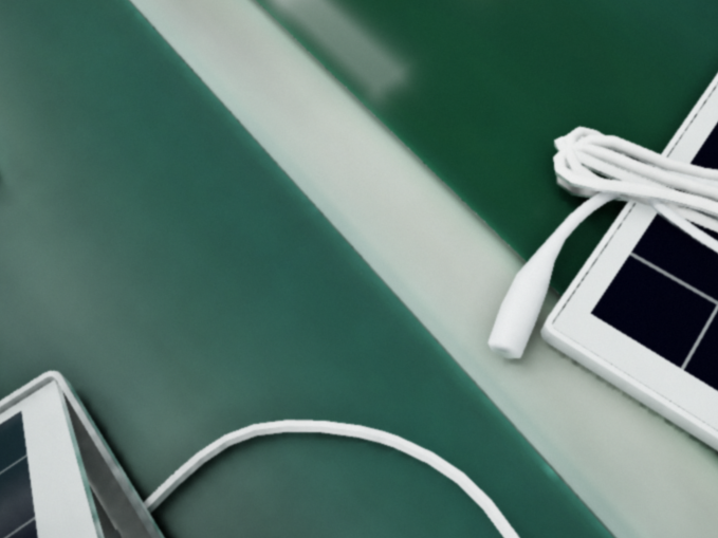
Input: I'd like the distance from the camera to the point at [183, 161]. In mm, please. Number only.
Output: 243
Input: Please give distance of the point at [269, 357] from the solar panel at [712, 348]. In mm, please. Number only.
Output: 124
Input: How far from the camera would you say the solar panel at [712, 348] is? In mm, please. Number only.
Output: 196
